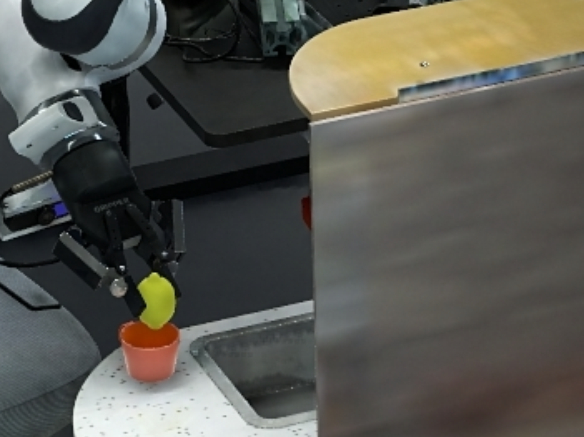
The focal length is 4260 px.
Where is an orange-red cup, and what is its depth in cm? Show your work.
Location: (143, 366)
Endpoints: (123, 351), (177, 351)
Apparent span = 177 − 123 = 54 px
Physical span ≈ 5.2 cm
Depth = focal length × physical span / apparent span = 4260 × 5.2 / 54 = 410.2 cm
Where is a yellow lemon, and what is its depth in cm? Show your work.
Location: (157, 291)
Endpoints: (156, 272), (156, 328)
Apparent span = 328 − 272 = 56 px
Physical span ≈ 5.7 cm
Depth = focal length × physical span / apparent span = 4260 × 5.7 / 56 = 433.6 cm
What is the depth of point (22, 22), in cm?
415.8
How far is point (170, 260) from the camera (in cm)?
410.6
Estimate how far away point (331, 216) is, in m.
3.71
